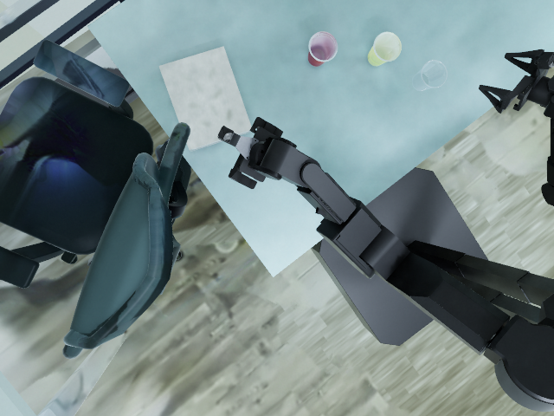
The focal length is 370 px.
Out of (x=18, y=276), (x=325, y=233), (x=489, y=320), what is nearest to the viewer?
(x=489, y=320)

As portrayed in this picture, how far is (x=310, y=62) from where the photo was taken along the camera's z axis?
100.6 cm

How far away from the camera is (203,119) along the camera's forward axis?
949 millimetres

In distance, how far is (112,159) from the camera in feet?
4.084

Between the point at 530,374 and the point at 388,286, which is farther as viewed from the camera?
the point at 388,286

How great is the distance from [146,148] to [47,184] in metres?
0.335

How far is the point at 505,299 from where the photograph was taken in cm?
95.8

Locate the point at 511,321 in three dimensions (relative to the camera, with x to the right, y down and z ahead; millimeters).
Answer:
(403, 196, 646)

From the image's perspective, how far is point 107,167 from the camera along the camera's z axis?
1.243m

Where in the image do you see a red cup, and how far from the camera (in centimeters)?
(323,54), 101.7 centimeters

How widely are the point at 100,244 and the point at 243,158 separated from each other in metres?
0.322

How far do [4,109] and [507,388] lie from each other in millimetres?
1536

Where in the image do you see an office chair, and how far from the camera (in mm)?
(80, 172), 1232 mm

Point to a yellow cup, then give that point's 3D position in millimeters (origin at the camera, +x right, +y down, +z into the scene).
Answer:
(382,52), at (291, -429, 1036)

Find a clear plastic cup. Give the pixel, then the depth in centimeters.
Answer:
[424,77], 105.5 centimeters

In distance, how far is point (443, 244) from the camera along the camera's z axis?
5.344ft

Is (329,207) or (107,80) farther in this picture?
(107,80)

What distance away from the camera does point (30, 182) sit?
1216 mm

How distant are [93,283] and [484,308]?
0.674m

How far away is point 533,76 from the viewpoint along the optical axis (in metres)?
0.883

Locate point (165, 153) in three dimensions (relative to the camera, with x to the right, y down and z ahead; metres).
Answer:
(-0.217, -0.106, 0.731)
